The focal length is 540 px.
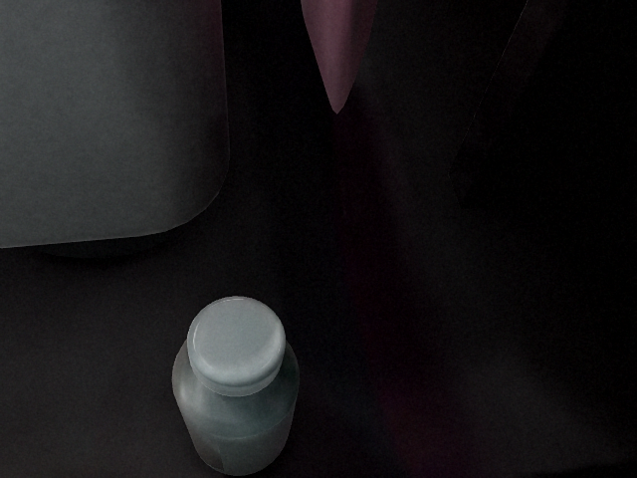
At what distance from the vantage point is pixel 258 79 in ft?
1.649

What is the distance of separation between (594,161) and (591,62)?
0.188 metres

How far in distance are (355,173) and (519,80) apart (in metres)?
0.154

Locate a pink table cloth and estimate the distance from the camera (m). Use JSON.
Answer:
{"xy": [333, 25], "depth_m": 0.217}

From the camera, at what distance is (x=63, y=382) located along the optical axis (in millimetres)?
335

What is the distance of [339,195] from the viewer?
437 millimetres

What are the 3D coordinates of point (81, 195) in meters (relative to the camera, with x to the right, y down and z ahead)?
(-0.128, -0.023, 0.291)

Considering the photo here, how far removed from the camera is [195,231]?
0.405 metres

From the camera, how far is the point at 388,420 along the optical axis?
34.2 centimetres

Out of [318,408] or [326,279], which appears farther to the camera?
[326,279]

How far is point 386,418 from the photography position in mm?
343

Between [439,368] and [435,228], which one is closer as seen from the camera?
[439,368]

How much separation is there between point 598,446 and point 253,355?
0.264 meters

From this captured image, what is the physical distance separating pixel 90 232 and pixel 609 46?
0.563 meters

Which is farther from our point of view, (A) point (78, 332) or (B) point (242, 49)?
(B) point (242, 49)

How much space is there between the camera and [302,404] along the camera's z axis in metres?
0.342

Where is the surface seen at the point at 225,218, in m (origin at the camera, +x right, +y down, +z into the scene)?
(-0.071, -0.016, 0.414)

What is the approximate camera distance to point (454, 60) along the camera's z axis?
0.546m
